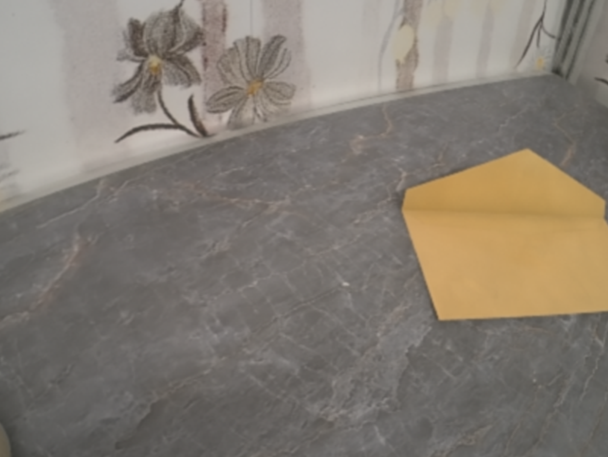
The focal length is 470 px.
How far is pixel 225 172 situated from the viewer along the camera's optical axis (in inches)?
15.69

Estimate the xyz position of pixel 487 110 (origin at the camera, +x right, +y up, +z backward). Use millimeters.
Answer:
(225, 148, -541)

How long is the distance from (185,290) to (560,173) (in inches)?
13.16

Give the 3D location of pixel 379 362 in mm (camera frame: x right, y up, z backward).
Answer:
(46, -80, -275)

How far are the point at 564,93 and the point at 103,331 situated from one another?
0.692 meters

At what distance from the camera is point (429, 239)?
1.167 ft

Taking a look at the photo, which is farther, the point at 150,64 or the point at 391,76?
the point at 391,76

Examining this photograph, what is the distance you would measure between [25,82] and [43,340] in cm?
22.2

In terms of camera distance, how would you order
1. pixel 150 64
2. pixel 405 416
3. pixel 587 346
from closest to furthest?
pixel 405 416 < pixel 587 346 < pixel 150 64

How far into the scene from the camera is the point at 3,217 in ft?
1.114

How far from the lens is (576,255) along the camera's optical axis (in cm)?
36.0

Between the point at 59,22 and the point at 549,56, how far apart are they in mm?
767

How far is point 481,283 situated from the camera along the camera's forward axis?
0.327m

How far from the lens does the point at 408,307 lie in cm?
30.8

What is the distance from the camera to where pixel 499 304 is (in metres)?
0.313

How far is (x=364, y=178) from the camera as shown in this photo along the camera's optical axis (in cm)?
40.8

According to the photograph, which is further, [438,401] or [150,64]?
[150,64]
